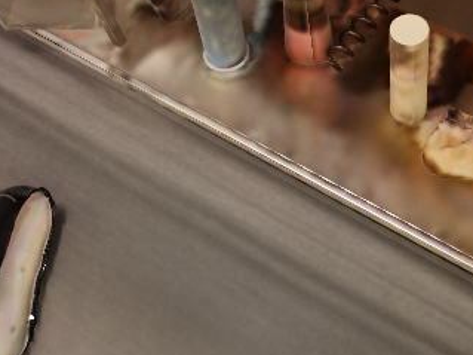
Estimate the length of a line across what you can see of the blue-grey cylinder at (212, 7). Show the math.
Real span ≈ 4.9 cm
Opposite edges: (194, 11), (237, 2)
Span in pixels = sqrt((237 - 194)^2 + (11 - 2)^2) = 44 px
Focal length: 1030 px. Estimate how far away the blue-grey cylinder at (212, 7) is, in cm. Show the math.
Depth = focal length * real span / span in pixels = 1030 * 4.9 / 44 = 114.7 cm
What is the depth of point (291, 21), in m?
1.16
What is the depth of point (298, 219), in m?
1.10
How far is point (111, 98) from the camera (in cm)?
122.5
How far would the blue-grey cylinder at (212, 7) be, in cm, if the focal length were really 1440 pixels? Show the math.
Depth = focal length * real span / span in pixels = 1440 * 4.9 / 44 = 160.4 cm
